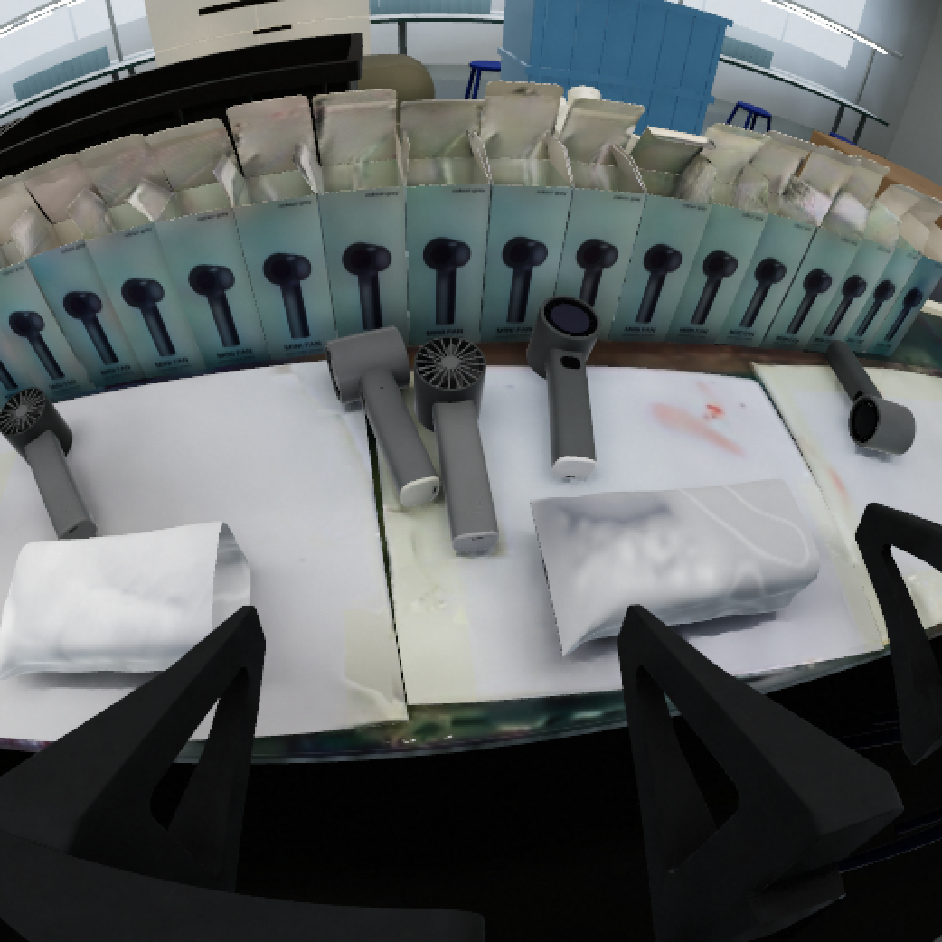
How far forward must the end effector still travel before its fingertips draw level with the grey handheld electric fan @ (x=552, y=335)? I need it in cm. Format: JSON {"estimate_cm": 34.9}
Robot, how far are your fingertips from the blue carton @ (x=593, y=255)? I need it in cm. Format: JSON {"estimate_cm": 43.7}
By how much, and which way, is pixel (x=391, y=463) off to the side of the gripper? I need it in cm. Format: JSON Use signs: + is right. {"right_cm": -3.3}
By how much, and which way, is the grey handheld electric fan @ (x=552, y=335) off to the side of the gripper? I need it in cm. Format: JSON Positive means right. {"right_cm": 9.7}
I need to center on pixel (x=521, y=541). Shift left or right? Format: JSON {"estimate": "right"}
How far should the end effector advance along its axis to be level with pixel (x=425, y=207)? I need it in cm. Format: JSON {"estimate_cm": 37.7}
